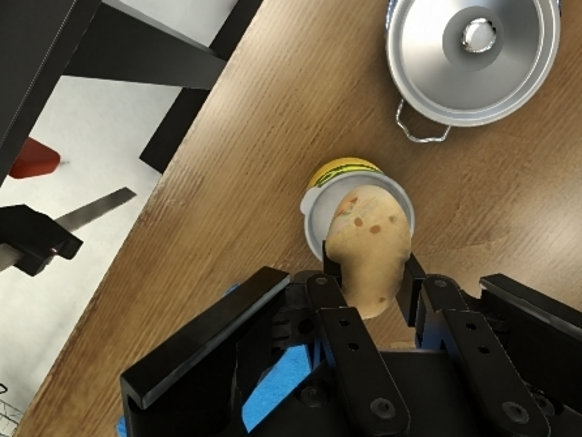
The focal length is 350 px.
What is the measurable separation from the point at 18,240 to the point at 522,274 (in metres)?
0.381

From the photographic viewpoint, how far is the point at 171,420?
0.074 m

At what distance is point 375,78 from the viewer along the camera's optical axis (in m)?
0.229

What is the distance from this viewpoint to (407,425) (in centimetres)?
6.6

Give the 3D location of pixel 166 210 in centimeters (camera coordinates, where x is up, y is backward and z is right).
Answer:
(0.7, -26.6, -9.4)

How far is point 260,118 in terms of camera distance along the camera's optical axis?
0.241 metres

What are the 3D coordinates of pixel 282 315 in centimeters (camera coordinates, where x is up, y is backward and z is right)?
(-3.1, -11.7, -0.2)

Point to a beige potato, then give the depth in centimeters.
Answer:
(367,236), 13.5 centimeters

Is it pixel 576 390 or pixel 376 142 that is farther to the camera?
pixel 376 142

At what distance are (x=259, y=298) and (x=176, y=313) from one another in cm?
21.4

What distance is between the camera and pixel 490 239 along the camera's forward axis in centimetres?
26.4

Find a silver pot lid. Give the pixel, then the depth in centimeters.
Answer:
(448, 60), 19.2 centimeters

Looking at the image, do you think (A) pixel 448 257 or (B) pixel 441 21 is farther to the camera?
(A) pixel 448 257

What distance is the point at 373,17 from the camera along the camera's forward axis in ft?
0.711

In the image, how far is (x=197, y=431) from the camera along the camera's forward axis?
2.95 inches

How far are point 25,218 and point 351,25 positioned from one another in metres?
0.285

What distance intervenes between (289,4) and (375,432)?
23.4 centimetres

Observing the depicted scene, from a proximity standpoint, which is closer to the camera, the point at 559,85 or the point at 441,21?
the point at 441,21

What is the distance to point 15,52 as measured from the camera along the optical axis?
0.171 metres
